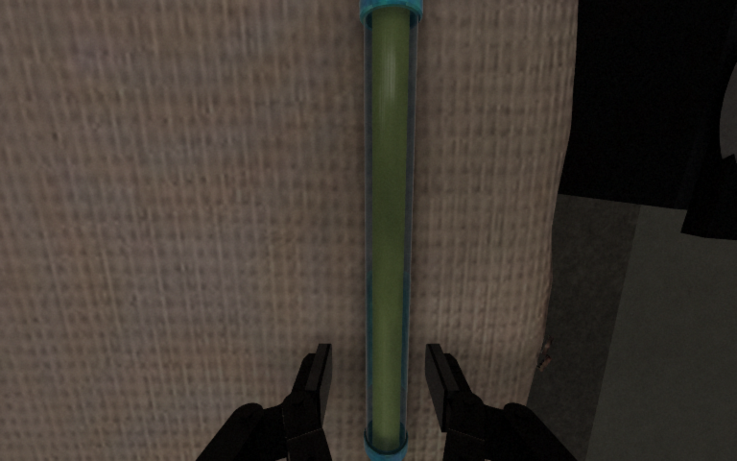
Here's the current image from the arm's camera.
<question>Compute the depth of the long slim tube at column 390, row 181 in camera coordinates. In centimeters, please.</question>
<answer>14.7</answer>
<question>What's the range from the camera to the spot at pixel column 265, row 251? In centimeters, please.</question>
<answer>18.4</answer>
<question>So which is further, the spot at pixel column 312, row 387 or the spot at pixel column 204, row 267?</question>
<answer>spot at pixel column 204, row 267</answer>
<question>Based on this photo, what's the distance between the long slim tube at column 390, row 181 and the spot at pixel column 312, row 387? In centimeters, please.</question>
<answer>10.3</answer>
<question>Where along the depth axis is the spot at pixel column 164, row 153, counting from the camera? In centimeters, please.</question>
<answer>17.0</answer>
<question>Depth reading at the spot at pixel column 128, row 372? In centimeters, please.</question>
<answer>20.1</answer>
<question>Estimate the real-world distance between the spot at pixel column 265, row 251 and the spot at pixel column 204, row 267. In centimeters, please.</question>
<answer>4.1</answer>
